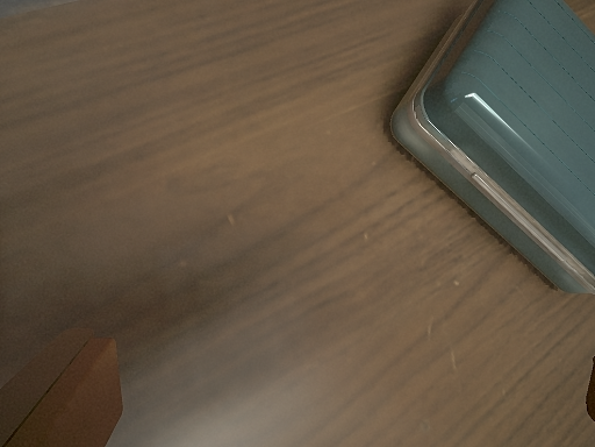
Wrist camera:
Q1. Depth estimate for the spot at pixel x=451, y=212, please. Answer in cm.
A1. approx. 20.9 centimeters

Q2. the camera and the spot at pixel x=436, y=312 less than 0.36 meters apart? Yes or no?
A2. yes

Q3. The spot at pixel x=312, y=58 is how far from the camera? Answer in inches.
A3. approx. 7.7 inches

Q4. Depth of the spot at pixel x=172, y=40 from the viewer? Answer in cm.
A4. approx. 17.4 centimeters

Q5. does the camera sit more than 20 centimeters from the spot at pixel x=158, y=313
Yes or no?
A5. no

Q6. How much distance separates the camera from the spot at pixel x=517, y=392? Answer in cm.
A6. approx. 20.6 centimeters

